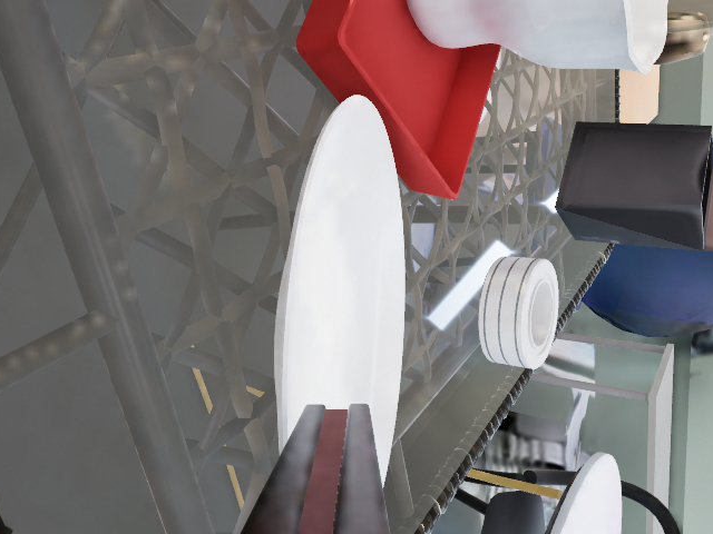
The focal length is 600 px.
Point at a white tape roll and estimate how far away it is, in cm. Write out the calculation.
Pixel: (508, 307)
Edges: (511, 365), (524, 257)
Size in pixels = sqrt((524 - 511)^2 + (365 - 257)^2) = 109 px
Real size: about 6.6 cm
Depth = focal length * real size / size in pixels = 600 * 6.6 / 109 = 36.3 cm
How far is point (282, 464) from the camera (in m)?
0.096
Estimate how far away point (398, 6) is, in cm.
25.4
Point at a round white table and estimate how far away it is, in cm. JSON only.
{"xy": [584, 496], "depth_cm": 59.2}
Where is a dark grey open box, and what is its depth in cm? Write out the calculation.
Pixel: (621, 190)
Edges: (677, 249), (687, 124)
Size in pixels = sqrt((687 - 677)^2 + (249 - 124)^2) = 125 px
Real size: about 9.5 cm
Depth = focal length * real size / size in pixels = 600 * 9.5 / 125 = 45.6 cm
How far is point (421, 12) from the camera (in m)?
0.255
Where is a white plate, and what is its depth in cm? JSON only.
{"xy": [340, 186], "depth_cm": 20.1}
